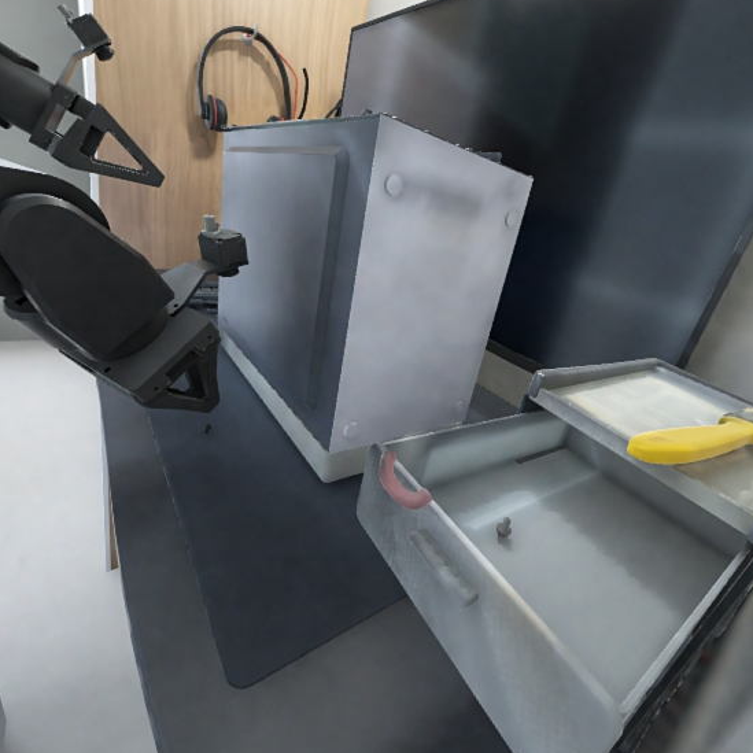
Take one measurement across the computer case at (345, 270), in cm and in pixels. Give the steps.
Real size: about 28.2 cm
Edge pixels: (296, 444), (389, 115)
Apparent size = sqrt((389 - 296)^2 + (444 - 115)^2) = 342 px
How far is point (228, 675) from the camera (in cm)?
19.6
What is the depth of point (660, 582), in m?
0.18
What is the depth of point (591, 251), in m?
0.41
